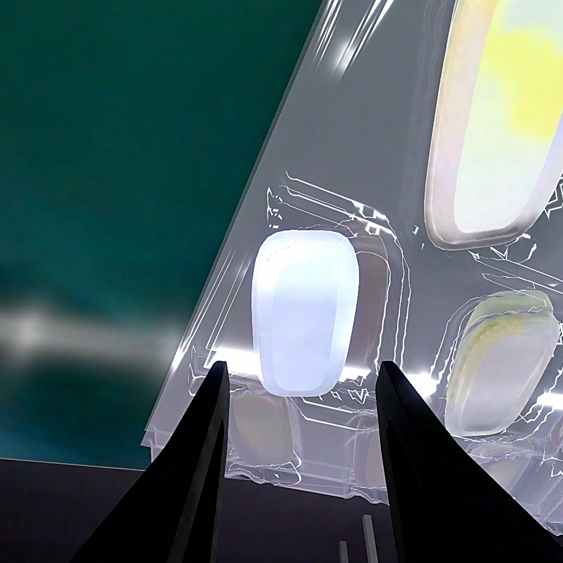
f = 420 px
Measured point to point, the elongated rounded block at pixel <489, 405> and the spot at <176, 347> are 0.118 m apart.
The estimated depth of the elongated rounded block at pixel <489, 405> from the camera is 0.152 m.
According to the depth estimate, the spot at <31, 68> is 0.097 m from the camera.
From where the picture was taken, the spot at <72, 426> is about 0.202 m away.
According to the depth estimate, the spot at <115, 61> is 0.096 m from the camera.
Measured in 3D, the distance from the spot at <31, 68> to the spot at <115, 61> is 0.020 m.
